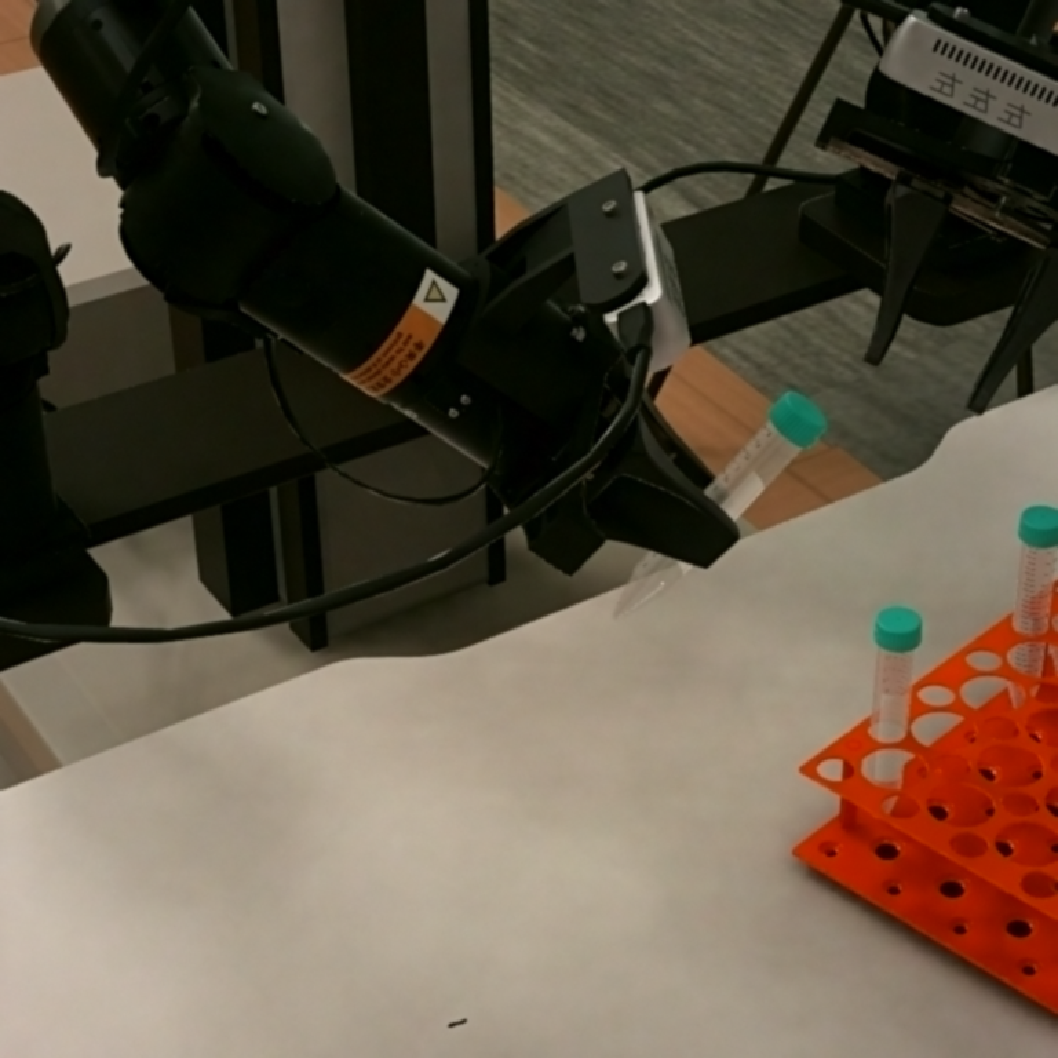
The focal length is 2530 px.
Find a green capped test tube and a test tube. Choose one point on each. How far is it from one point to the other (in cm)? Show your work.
Green capped test tube: at (1040, 569), depth ≈ 117.6 cm
Test tube: at (740, 486), depth ≈ 96.4 cm
Gap across the image ≈ 16.1 cm
Depth gap = 117.6 − 96.4 = 21.2 cm
Distance = √(gap across the image² + depth gap²) = √(16.1² + 21.2²) = 26.6 cm
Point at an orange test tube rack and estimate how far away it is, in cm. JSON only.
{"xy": [936, 864], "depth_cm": 113.7}
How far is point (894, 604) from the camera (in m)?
1.317
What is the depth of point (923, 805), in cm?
109.9
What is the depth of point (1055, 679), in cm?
117.0
